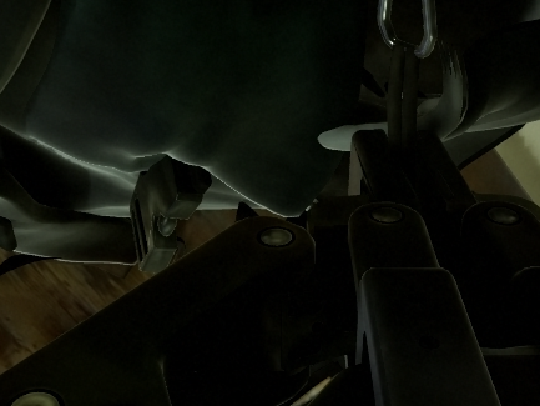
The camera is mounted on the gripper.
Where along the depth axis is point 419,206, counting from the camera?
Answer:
roughly 14.0 centimetres
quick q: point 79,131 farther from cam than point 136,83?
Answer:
yes
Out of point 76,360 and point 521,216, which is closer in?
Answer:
point 76,360
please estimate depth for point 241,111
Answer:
roughly 18.9 centimetres
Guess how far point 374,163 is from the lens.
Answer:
roughly 15.5 centimetres
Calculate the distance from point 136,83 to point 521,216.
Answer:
roughly 9.5 centimetres
